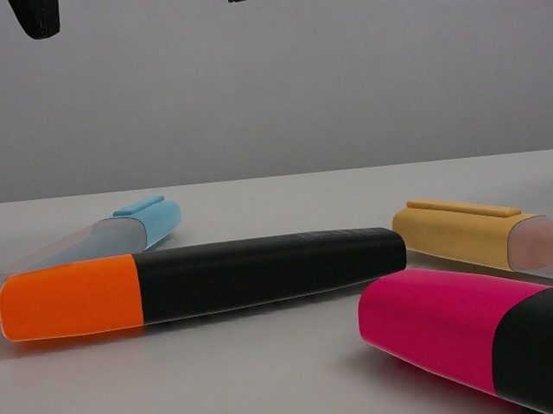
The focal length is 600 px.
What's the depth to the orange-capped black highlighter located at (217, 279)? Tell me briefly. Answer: Looks like 146mm.
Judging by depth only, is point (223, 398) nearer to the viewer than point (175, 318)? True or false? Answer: true
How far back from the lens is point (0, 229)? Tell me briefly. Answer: It's 321mm away.
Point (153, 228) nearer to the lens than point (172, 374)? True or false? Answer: false
